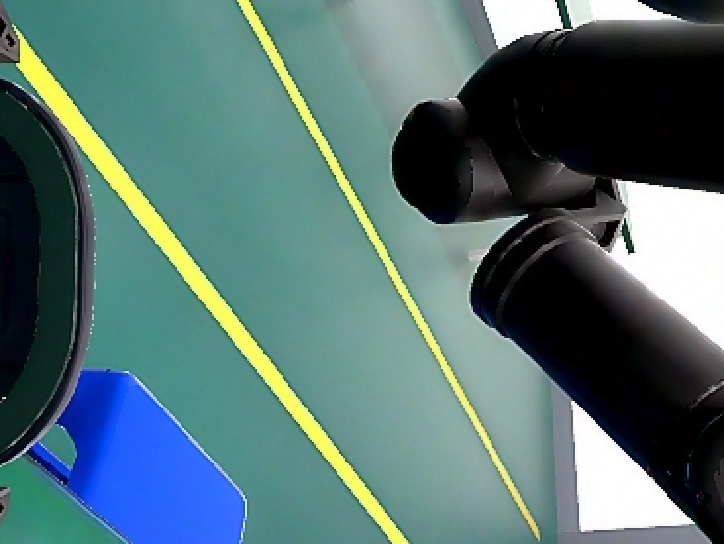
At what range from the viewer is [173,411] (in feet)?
6.441

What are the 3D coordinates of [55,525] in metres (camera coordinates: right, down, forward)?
(-0.145, 0.120, 0.457)

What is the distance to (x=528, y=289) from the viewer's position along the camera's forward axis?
0.543 metres

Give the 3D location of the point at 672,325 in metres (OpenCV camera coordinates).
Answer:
(0.160, 0.027, 0.507)

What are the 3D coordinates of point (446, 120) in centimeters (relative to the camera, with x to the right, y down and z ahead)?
(4.8, -8.7, 55.2)

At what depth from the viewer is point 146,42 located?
6.836 ft

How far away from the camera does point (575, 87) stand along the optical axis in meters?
0.487

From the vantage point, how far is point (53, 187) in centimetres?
17.3

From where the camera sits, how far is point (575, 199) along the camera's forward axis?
0.619 metres

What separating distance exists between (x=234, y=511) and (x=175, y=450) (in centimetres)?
15.1

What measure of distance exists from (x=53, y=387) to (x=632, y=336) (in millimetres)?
383

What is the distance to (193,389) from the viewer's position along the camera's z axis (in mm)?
2049

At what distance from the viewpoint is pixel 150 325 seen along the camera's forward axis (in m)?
1.929

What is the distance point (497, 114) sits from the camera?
538 mm
